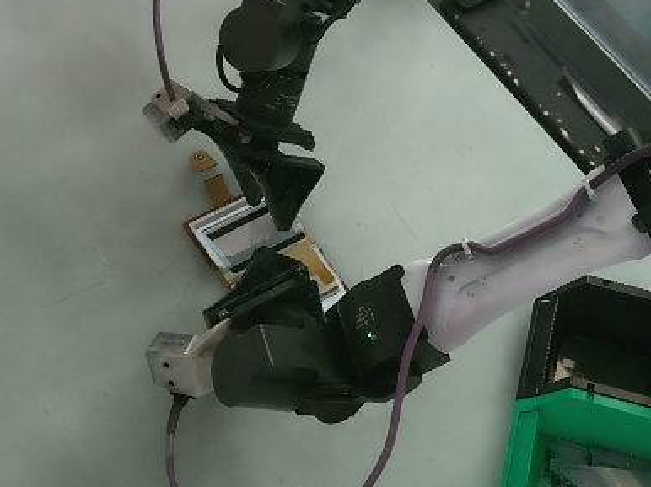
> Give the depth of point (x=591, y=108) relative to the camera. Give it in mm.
1293 millimetres
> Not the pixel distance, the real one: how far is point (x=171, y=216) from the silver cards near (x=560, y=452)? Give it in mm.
451 millimetres
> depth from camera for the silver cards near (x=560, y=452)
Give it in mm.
1066 millimetres
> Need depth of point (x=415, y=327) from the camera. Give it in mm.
832 millimetres
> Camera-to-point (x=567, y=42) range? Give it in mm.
1347 millimetres
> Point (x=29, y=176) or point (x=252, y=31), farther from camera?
Point (x=29, y=176)
